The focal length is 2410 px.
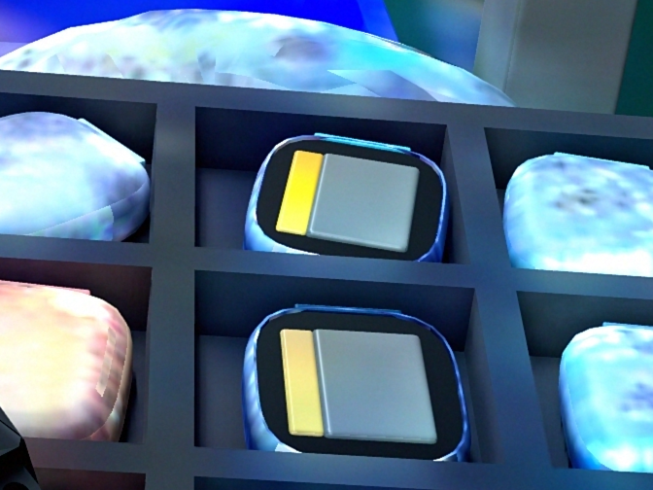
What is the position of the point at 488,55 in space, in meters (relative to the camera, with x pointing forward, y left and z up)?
(0.702, -0.047, 0.055)

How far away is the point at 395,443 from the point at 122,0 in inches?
13.65

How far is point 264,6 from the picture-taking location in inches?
31.34

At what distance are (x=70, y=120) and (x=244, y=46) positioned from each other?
133mm

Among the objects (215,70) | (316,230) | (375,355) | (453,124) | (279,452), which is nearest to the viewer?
(279,452)

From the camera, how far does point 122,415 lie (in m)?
0.480

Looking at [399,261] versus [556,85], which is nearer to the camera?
[399,261]

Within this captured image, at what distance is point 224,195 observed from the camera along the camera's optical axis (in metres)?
0.570

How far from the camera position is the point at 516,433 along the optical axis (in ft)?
1.559

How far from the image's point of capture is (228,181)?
1.888 ft

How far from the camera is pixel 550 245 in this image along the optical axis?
53.7cm

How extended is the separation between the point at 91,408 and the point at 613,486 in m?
0.102

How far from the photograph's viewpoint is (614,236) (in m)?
0.541

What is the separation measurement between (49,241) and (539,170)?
0.121 m

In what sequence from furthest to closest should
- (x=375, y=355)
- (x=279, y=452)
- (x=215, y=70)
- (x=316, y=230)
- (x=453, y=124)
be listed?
(x=215, y=70) → (x=453, y=124) → (x=316, y=230) → (x=375, y=355) → (x=279, y=452)

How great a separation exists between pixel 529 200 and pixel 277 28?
0.161m

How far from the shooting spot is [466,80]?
2.234 feet

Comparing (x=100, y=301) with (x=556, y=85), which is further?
(x=556, y=85)

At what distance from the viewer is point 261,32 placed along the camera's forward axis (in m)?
0.689

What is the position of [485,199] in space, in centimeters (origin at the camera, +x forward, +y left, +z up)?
(55.0, -3.6, 1.0)

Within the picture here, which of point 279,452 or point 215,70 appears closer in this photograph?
point 279,452

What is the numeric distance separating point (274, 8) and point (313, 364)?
1.054 ft

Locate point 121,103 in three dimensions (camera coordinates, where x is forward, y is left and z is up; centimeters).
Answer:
(56.9, 4.8, 3.3)
